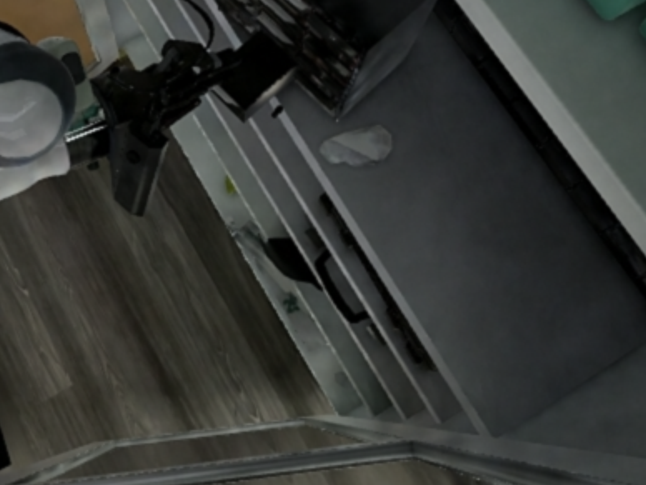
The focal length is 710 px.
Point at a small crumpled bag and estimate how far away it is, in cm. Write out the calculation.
Location: (372, 142)
Edges: (323, 155), (390, 141)
Apparent size = sqrt((390 - 323)**2 + (155 - 141)**2) = 68 px
Actual size ~ 8.8 cm
Depth = focal length * actual size / apparent size = 710 * 8.8 / 68 = 91.9 cm
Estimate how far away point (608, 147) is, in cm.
41.7
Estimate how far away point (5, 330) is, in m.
1.939
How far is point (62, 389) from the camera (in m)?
1.897
